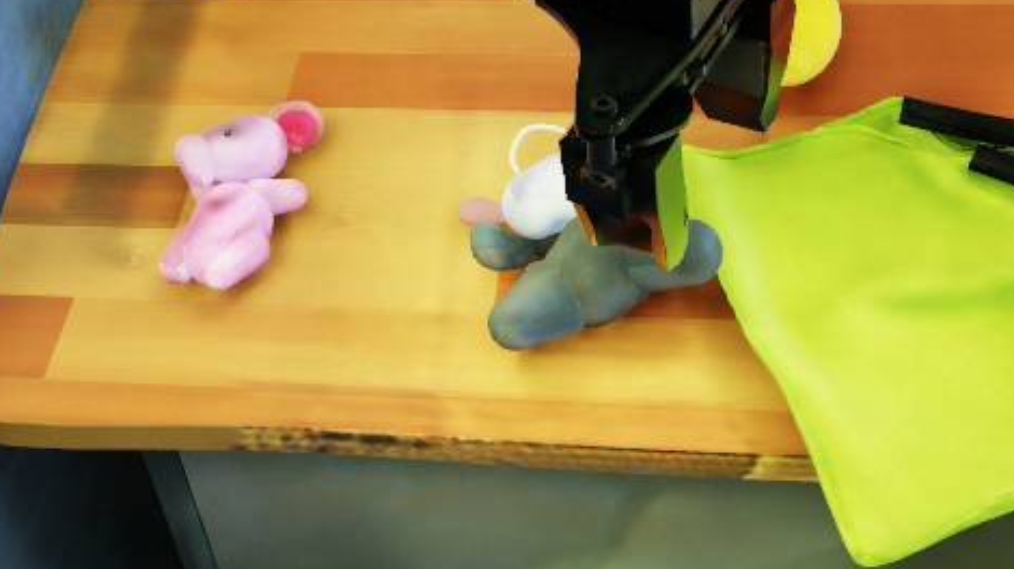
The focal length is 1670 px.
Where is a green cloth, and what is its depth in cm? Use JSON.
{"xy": [971, 384], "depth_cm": 45.4}
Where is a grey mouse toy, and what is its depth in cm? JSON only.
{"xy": [587, 272], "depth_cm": 47.7}
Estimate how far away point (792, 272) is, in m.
0.489
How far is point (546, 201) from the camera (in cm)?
49.1
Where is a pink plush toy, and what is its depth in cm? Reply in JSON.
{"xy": [223, 229], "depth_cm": 50.8}
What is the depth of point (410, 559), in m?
0.541
